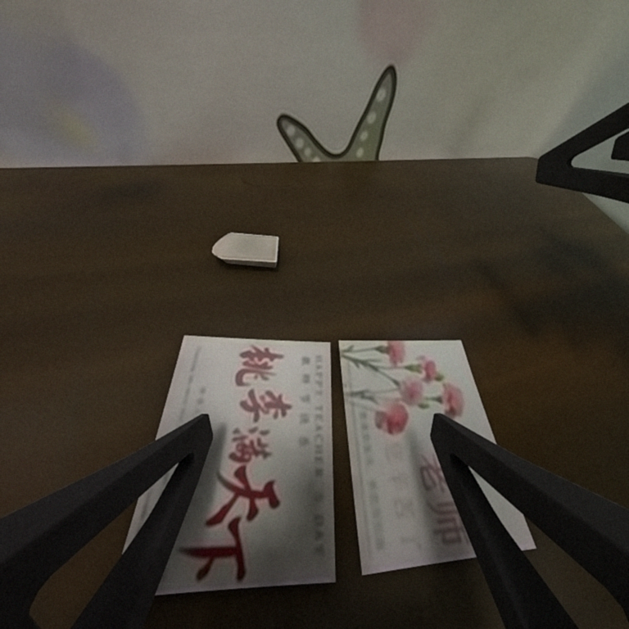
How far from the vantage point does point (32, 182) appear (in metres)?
0.18

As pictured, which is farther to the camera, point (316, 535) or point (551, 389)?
point (551, 389)

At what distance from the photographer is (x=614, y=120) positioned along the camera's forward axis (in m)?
0.10

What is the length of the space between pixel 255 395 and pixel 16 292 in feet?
0.54

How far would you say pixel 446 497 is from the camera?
118 mm

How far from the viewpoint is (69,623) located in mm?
85

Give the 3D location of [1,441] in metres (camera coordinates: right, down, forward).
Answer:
(-0.150, 0.061, 0.106)

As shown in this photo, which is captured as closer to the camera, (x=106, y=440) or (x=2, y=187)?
(x=106, y=440)

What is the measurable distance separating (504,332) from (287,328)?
0.548ft

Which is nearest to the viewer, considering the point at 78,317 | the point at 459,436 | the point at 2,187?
the point at 459,436

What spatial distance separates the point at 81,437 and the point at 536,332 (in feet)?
0.99

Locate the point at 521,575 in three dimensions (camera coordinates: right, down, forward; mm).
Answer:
(58, 74, 63)

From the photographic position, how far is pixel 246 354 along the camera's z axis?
137mm

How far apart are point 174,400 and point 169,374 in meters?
0.02

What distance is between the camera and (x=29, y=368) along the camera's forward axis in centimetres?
12.1

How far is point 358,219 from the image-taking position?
209 mm

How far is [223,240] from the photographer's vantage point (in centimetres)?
16.4
